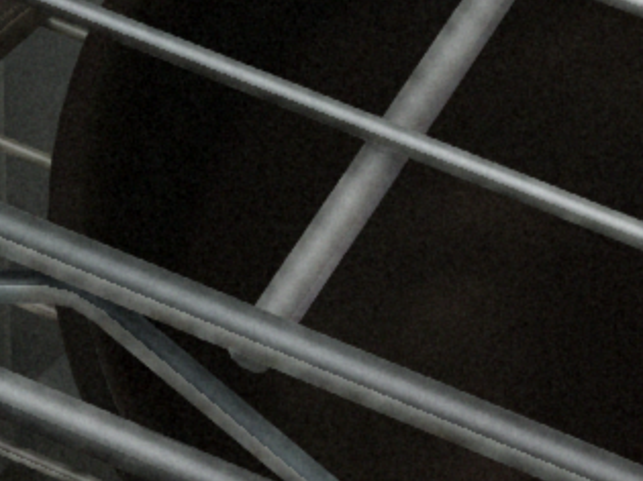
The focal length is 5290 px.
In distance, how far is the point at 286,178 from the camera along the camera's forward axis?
94.7cm

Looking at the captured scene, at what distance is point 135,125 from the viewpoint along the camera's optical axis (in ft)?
3.04

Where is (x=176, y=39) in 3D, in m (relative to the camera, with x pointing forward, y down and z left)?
(0.563, -0.021, 0.015)

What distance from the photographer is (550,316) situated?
93.0 cm

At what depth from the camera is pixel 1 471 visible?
1.78 meters

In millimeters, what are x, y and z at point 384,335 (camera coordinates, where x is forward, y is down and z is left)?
(926, 17, -11)

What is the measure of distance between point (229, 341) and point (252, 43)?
0.42 meters

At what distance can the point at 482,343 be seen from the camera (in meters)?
0.93

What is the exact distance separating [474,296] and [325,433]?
0.04 metres

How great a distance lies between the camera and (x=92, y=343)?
0.87 m

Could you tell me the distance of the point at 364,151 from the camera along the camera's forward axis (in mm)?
558

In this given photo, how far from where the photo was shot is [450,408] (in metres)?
0.53

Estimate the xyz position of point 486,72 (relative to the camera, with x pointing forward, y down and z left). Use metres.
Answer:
(0.967, -0.031, -0.030)

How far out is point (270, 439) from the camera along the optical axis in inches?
21.67
